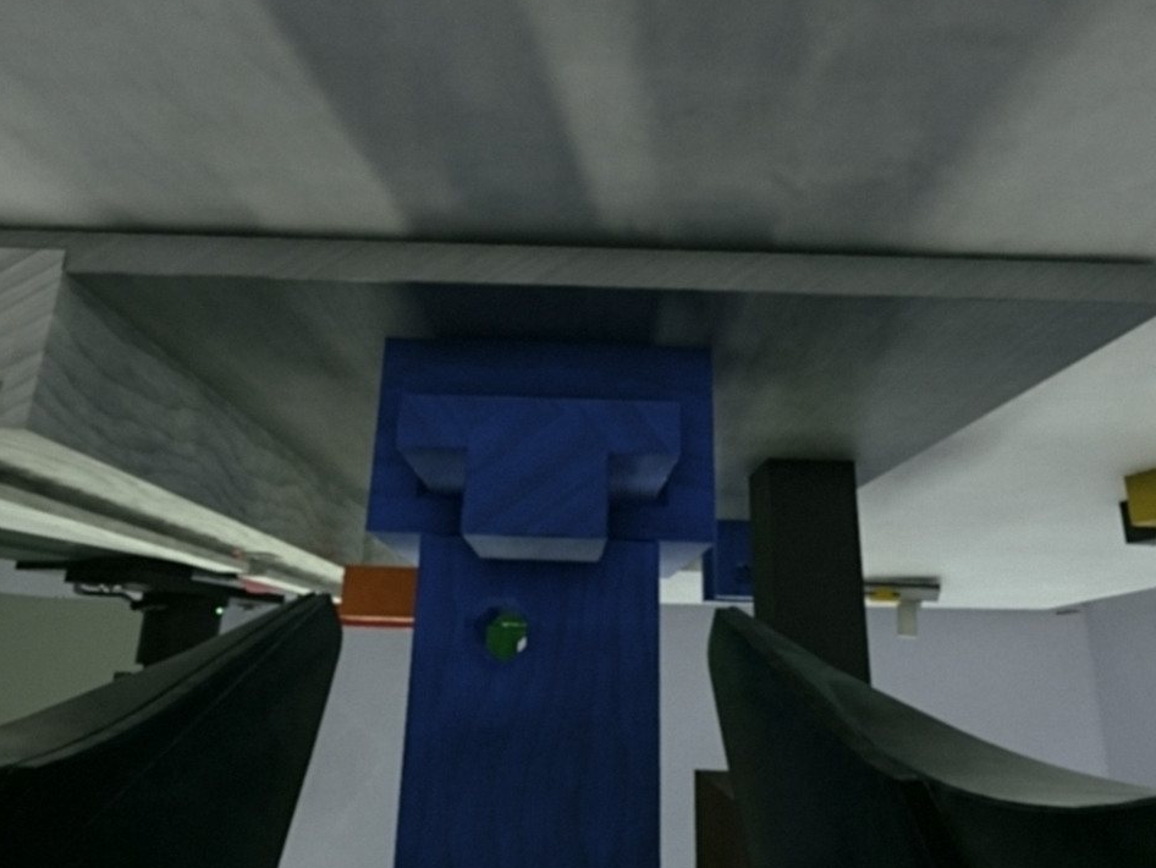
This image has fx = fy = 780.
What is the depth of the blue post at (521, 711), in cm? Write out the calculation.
Physical span ≈ 4.0 cm
Edge pixels: (405, 708), (659, 715)
Span in the image = sqrt((659 - 405)^2 + (715 - 708)^2) = 254 px
Distance = focal length * physical span / span in the image = 780 * 4.0 / 254 = 12.3 cm
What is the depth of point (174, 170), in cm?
11.0
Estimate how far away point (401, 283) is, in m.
0.122
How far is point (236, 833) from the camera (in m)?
0.105
